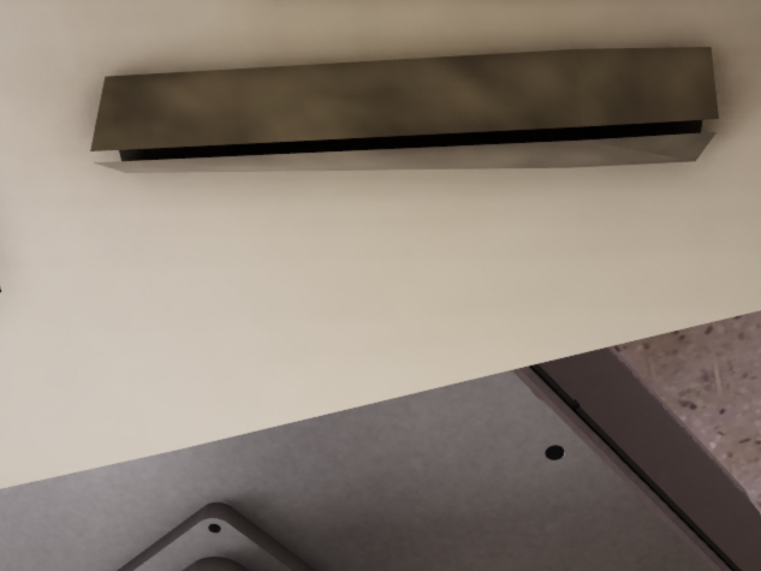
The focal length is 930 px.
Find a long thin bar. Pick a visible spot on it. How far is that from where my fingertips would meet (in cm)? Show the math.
Where the fingertips would meet: pixel (405, 179), depth ~ 8.5 cm
Long thin bar: pixel (535, 97), depth ~ 9.6 cm
Ahead = object depth - fingertip depth = 9.6 - 8.5 = 1.1 cm
Right of the fingertips ~ 1.3 cm
Down from the fingertips ~ -1.0 cm
Distance = sqrt(ahead**2 + right**2 + down**2) = sqrt(1.1**2 + 1.3**2 + (-1.0)**2) = 2.0 cm
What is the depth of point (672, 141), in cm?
9.7
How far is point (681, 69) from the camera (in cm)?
9.6
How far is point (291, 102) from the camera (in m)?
0.096
